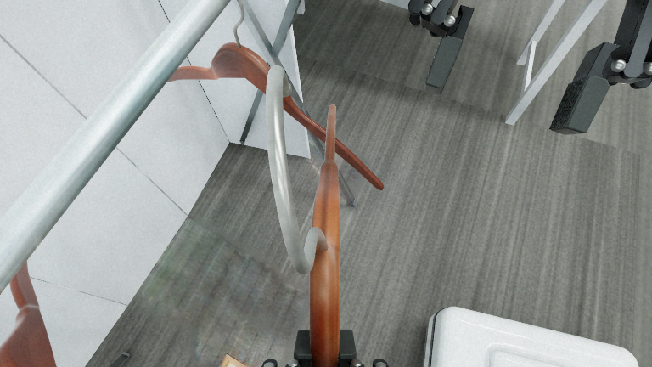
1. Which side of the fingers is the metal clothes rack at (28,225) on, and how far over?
7.3 inches to the left
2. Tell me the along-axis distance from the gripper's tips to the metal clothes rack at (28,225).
around 1.9 inches
